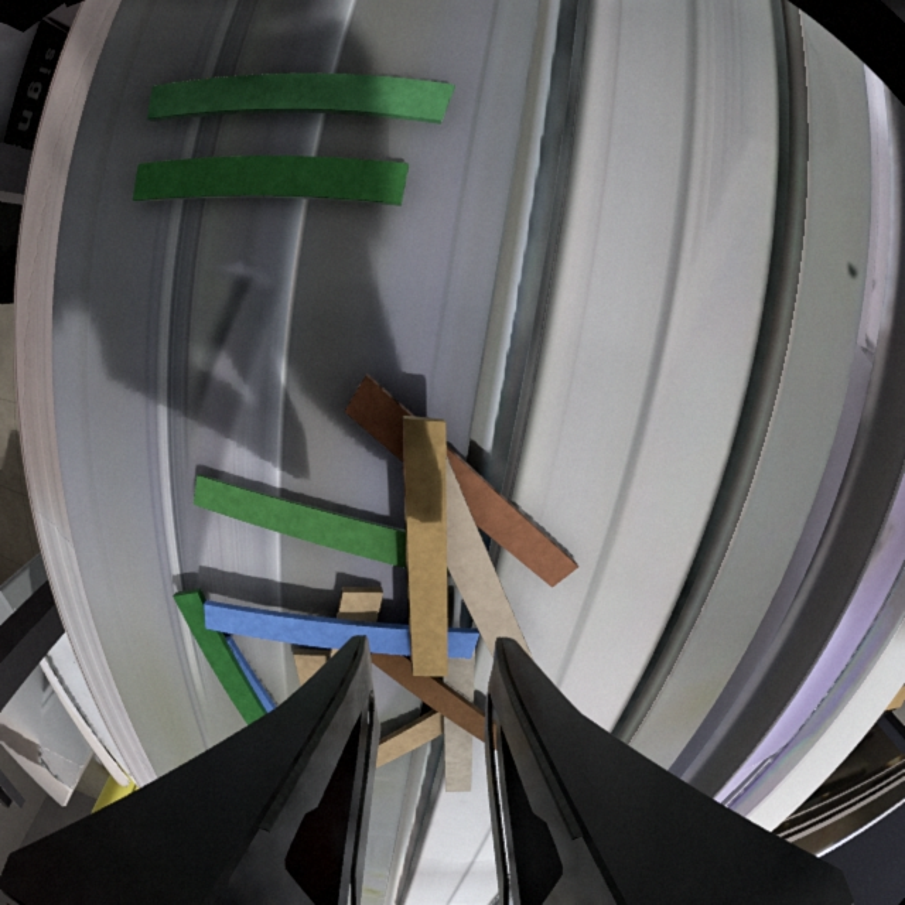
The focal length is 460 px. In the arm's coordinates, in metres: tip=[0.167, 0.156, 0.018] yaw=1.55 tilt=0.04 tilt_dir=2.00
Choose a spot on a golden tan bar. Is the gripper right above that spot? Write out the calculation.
Golden tan bar: pixel (429, 593)
Going straight down, the gripper lands at: (426, 580)
Error right in the picture ≈ 0.000 m
Error up in the picture ≈ -0.004 m
Picture right, in the arm's axes = (cos(yaw), sin(yaw)) = (cos(1.55), sin(1.55)) = (0.021, 1.000)
Picture up, in the arm's axes = (-sin(yaw), cos(yaw)) = (-1.000, 0.021)
Move = error right × picture right + error up × picture up = 0.000 × (0.021, 1.000) + (-0.004) × (-1.000, 0.021) = (0.004, 0.000) m
Target = tip + move = (0.167, 0.156) + (0.004, 0.000) = (0.171, 0.156) m
Distance to move = √(0.004² + 0.000²) = 0.004 m
Lined up (within 0.02 m)? 0.004 < 0.02, so yes
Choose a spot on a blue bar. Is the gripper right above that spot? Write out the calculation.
Blue bar: pixel (399, 637)
Going straight down, the gripper lands at: (426, 580)
Error right in the picture ≈ -0.008 m
Error up in the picture ≈ -0.024 m
Picture right, in the arm's axes = (cos(yaw), sin(yaw)) = (cos(1.55), sin(1.55)) = (0.021, 1.000)
Picture up, in the arm's axes = (-sin(yaw), cos(yaw)) = (-1.000, 0.021)
Move = error right × picture right + error up × picture up = -0.008 × (0.021, 1.000) + (-0.024) × (-1.000, 0.021) = (0.024, -0.009) m
Target = tip + move = (0.167, 0.156) + (0.024, -0.009) = (0.191, 0.147) m
Distance to move = √(0.024² + (-0.009)²) = 0.026 m
Lined up (within 0.02 m)? 0.026 ≥ 0.02, so no
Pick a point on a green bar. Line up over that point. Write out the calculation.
Green bar: pixel (205, 497)
Going straight down, the gripper lands at: (426, 580)
Error right in the picture ≈ -0.064 m
Error up in the picture ≈ 0.021 m
Picture right, in the arm's axes = (cos(yaw), sin(yaw)) = (cos(1.55), sin(1.55)) = (0.021, 1.000)
Picture up, in the arm's axes = (-sin(yaw), cos(yaw)) = (-1.000, 0.021)
Move = error right × picture right + error up × picture up = -0.064 × (0.021, 1.000) + 0.021 × (-1.000, 0.021) = (-0.022, -0.064) m
Target = tip + move = (0.167, 0.156) + (-0.022, -0.064) = (0.145, 0.092) m
Distance to move = √((-0.022)² + (-0.064)²) = 0.068 m
Already lined up (within 0.02 m)? 0.068 ≥ 0.02, so no
